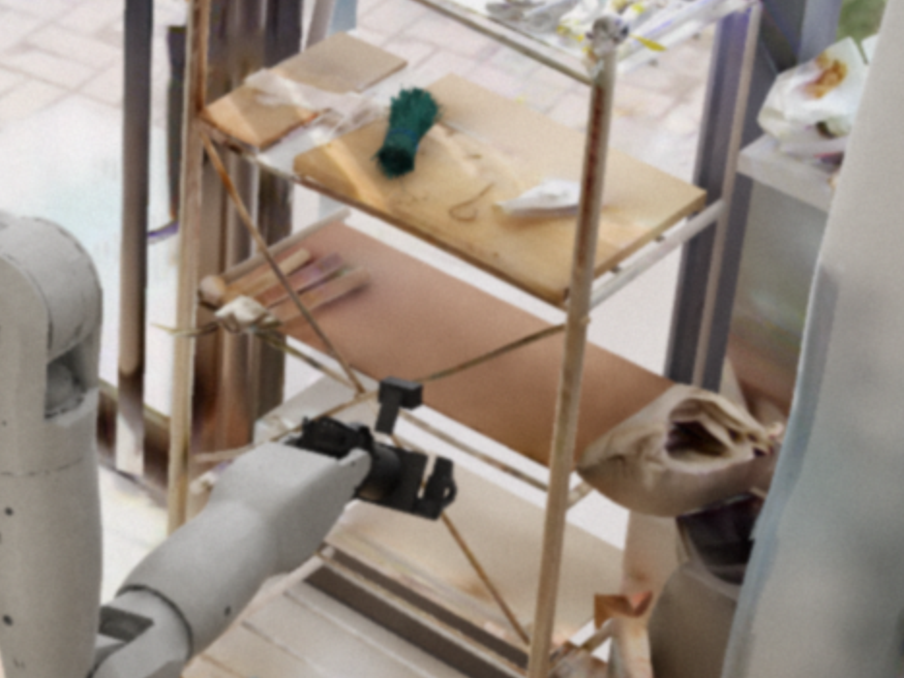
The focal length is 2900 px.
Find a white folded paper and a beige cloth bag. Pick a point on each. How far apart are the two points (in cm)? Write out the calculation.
White folded paper: pixel (560, 194), depth ≈ 335.0 cm
Beige cloth bag: pixel (682, 429), depth ≈ 325.8 cm
Difference in the image plane ≈ 29.8 cm
Depth difference = 335.0 - 325.8 = 9.2 cm
Total distance = √(difference in the image plane² + depth difference²) = √(29.8² + 9.2²) = 31.2 cm
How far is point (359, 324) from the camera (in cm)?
363.9
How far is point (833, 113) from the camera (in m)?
3.150
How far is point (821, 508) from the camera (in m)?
3.020
